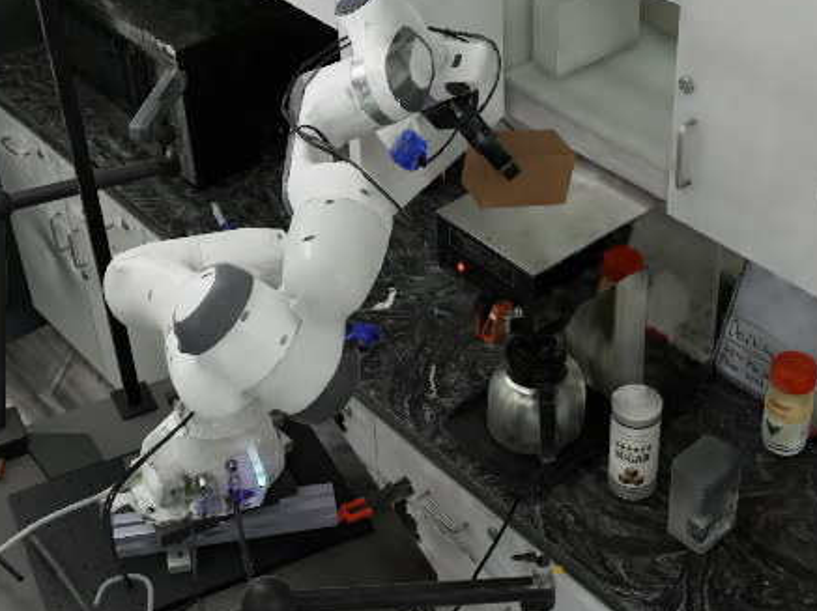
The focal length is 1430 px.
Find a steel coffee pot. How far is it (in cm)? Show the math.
Position in the image: (528, 408)
Opposite edges: (487, 398), (584, 398)
Apparent size = 584 − 487 = 97 px
True size ≈ 15.7 cm
Depth = focal length × true size ÷ apparent size = 1430 × 15.7 ÷ 97 = 231.5 cm
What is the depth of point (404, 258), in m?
2.825
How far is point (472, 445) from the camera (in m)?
2.371
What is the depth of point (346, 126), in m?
1.756
